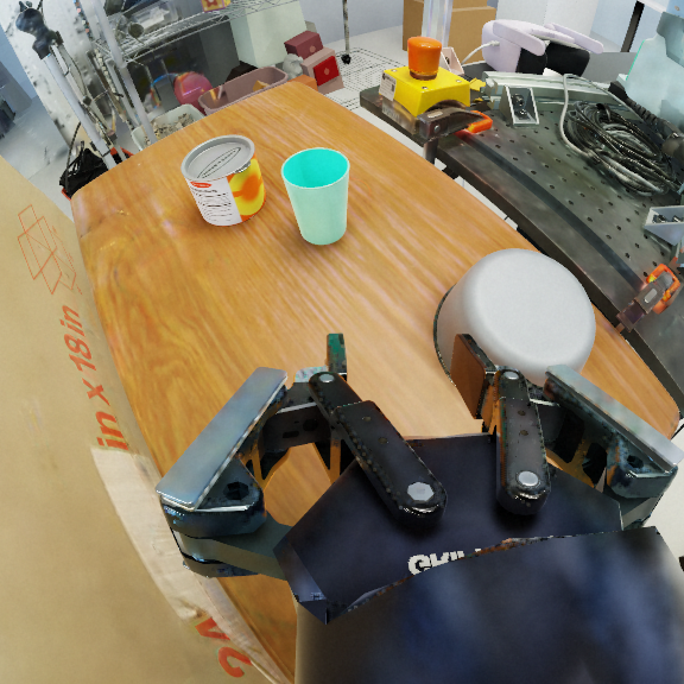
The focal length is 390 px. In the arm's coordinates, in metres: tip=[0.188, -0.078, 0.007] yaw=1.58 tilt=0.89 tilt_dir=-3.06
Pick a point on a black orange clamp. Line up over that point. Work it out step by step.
Black orange clamp: at (480, 121)
Going straight down, the gripper lands at: (386, 404)
Gap right in the image ≈ 0.132 m
Gap up in the image ≈ 0.305 m
Image right, in the arm's axes = (cos(yaw), sin(yaw)) = (cos(1.58), sin(1.58)) = (-0.009, 1.000)
Image up, in the arm's axes = (-sin(yaw), cos(yaw)) = (-1.000, -0.009)
Move = gap right × image right + gap up × image up = 0.132 × (-0.009, 1.000) + 0.305 × (-1.000, -0.009) = (-0.306, 0.129) m
Target = tip + move = (0.188, -0.078) + (-0.306, 0.129) = (-0.118, 0.051) m
Length of the move = √((-0.306)² + 0.129²) = 0.332 m
Already lined up (within 0.02 m)? 0.332 ≥ 0.02, so no
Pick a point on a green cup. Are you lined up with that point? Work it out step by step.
Green cup: at (320, 201)
Going straight down, the gripper lands at: (386, 404)
Gap right in the image ≈ -0.040 m
Gap up in the image ≈ 0.128 m
Image right, in the arm's axes = (cos(yaw), sin(yaw)) = (cos(1.58), sin(1.58)) = (-0.009, 1.000)
Image up, in the arm's axes = (-sin(yaw), cos(yaw)) = (-1.000, -0.009)
Move = gap right × image right + gap up × image up = -0.040 × (-0.009, 1.000) + 0.128 × (-1.000, -0.009) = (-0.128, -0.041) m
Target = tip + move = (0.188, -0.078) + (-0.128, -0.041) = (0.060, -0.119) m
Length of the move = √((-0.128)² + (-0.041)²) = 0.134 m
Lined up (within 0.02 m)? 0.134 ≥ 0.02, so no
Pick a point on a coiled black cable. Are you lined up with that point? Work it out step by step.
Coiled black cable: at (591, 121)
Going straight down, the gripper lands at: (386, 404)
Gap right in the image ≈ 0.269 m
Gap up in the image ≈ 0.297 m
Image right, in the arm's axes = (cos(yaw), sin(yaw)) = (cos(1.58), sin(1.58)) = (-0.009, 1.000)
Image up, in the arm's axes = (-sin(yaw), cos(yaw)) = (-1.000, -0.009)
Move = gap right × image right + gap up × image up = 0.269 × (-0.009, 1.000) + 0.297 × (-1.000, -0.009) = (-0.299, 0.266) m
Target = tip + move = (0.188, -0.078) + (-0.299, 0.266) = (-0.111, 0.188) m
Length of the move = √((-0.299)² + 0.266²) = 0.400 m
Lined up (within 0.02 m)? 0.400 ≥ 0.02, so no
